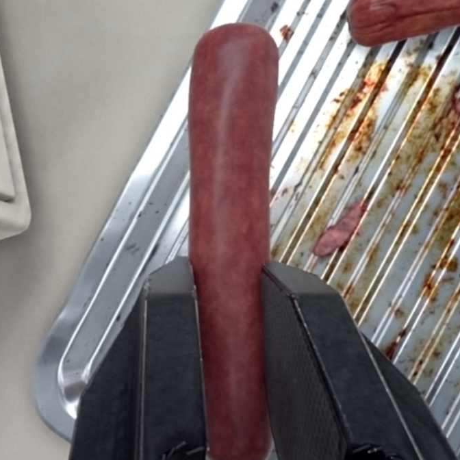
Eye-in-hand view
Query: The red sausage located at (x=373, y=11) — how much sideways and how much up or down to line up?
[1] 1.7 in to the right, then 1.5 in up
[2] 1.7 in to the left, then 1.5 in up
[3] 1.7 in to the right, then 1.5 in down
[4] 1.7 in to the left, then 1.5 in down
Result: 1
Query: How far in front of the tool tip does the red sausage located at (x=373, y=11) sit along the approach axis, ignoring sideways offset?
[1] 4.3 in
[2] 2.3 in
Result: 2
